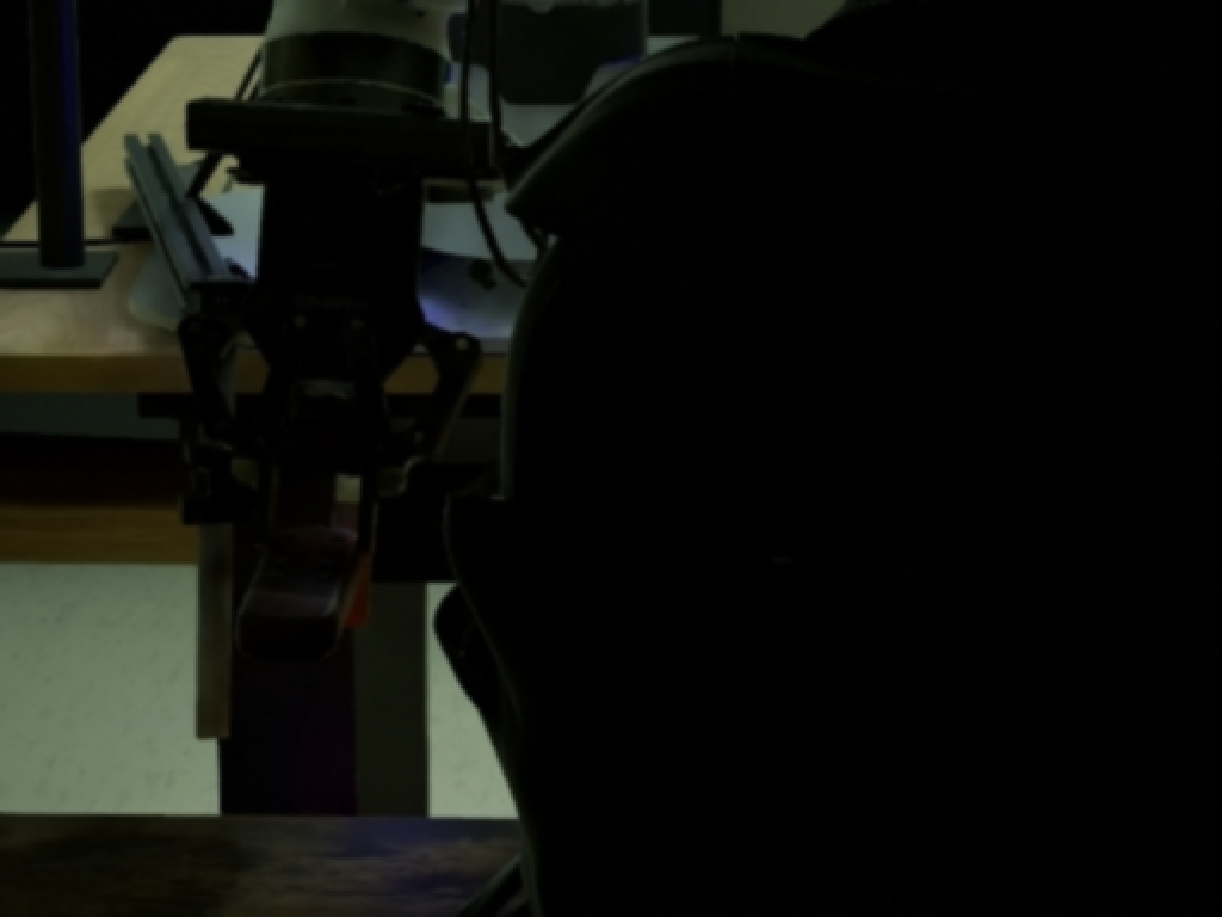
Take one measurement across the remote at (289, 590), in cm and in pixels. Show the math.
Physical size ≈ 4.5 cm
Endpoints: (253, 578), (347, 610)
Size in pixels = √((347 − 253)² + (610 − 578)²) = 99 px
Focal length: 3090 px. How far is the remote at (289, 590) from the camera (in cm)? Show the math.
Depth = focal length × physical size / size in pixels = 3090 × 4.5 / 99 = 140.5 cm
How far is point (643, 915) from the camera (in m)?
1.074
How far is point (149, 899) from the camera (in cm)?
128.5
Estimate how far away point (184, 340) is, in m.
1.391
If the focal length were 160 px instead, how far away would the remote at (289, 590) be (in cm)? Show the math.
Depth = focal length × physical size / size in pixels = 160 × 4.5 / 99 = 7.3 cm
